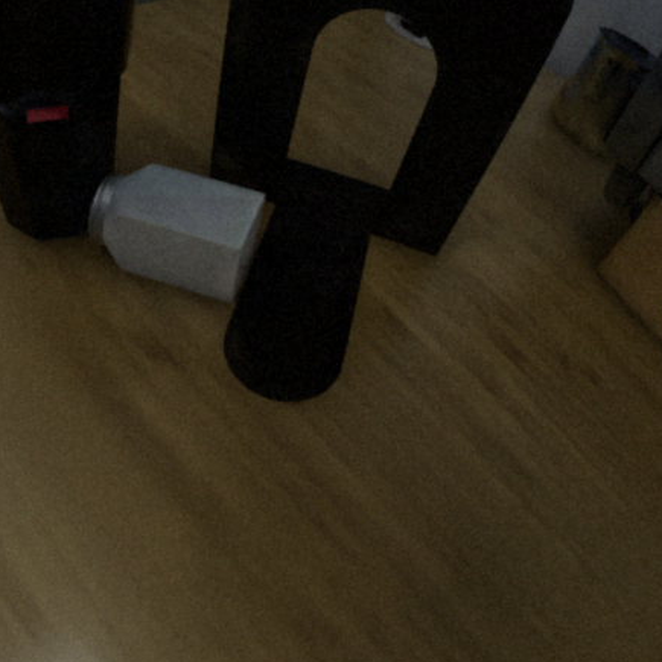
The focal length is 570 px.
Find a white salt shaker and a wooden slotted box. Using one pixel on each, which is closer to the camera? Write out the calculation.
White salt shaker: pixel (197, 250), depth ~ 21.1 cm
Wooden slotted box: pixel (661, 235), depth ~ 23.9 cm
Compare the depths: 21.1 < 23.9
Closer: white salt shaker
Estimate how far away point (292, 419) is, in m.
0.211
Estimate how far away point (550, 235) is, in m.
0.296
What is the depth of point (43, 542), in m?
0.173
